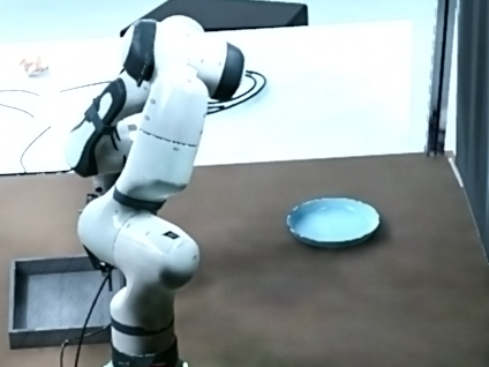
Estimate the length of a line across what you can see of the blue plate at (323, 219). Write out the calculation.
True span ≈ 18.4 cm
Opposite edges: (287, 223), (377, 223)
Apparent span = 377 - 287 = 90 px
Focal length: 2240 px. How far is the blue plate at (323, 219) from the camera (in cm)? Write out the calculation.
Distance = focal length · true span / apparent span = 2240 · 18.4 / 90 = 458.0 cm
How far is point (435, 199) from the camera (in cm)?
467.4
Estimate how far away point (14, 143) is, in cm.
508.3
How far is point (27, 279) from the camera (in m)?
4.50
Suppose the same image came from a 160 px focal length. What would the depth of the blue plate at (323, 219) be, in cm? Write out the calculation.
Distance = focal length · true span / apparent span = 160 · 18.4 / 90 = 32.7 cm
